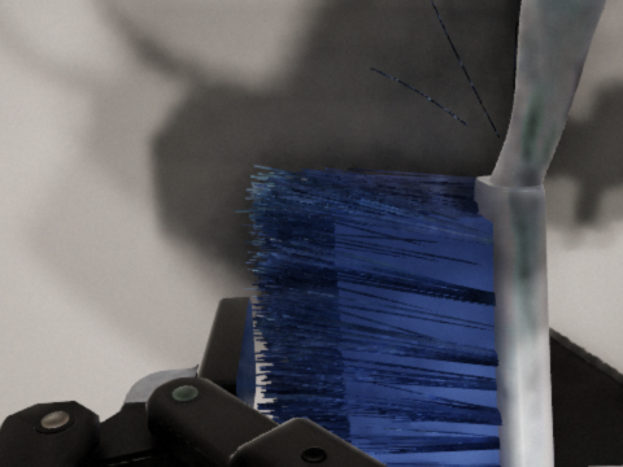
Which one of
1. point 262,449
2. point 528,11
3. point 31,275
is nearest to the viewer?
point 262,449

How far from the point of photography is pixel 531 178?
0.167 m

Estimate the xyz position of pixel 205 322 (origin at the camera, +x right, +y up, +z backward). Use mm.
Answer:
(-31, -26, -214)

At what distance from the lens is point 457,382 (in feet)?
0.568

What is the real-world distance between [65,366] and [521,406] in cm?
13.1

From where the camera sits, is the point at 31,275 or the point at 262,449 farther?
the point at 31,275

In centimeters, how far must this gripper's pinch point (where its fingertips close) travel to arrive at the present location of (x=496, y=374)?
2.2

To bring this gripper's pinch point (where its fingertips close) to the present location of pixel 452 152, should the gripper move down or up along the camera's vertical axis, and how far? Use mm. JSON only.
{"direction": "up", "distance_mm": 39}

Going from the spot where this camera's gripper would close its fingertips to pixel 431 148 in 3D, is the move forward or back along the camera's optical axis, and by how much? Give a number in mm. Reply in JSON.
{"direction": "forward", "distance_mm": 27}

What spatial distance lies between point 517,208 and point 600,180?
0.053m

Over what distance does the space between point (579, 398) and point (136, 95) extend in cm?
15.2

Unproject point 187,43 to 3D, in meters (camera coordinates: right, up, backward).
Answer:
(-0.032, 0.049, -0.188)

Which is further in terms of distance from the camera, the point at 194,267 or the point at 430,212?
the point at 194,267

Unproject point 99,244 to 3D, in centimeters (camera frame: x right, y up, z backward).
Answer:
(-6.0, -0.3, -20.5)

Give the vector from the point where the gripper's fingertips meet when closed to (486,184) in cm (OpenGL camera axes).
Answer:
(1.2, 2.9, -0.3)

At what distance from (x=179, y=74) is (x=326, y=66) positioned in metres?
0.038

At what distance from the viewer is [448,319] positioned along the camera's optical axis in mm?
171

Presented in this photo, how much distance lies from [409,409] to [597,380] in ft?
0.240

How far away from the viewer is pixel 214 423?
0.104 meters

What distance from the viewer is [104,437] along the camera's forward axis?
0.111 m

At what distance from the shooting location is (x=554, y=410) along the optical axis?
0.215m

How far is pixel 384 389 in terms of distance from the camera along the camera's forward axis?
17.0 cm

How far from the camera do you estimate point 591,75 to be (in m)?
0.193

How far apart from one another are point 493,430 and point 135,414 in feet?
0.312

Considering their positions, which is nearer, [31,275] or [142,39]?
[142,39]

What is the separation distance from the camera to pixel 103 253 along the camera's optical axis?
0.206 metres

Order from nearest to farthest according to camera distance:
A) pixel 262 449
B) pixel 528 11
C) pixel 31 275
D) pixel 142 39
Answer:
pixel 262 449 < pixel 528 11 < pixel 142 39 < pixel 31 275
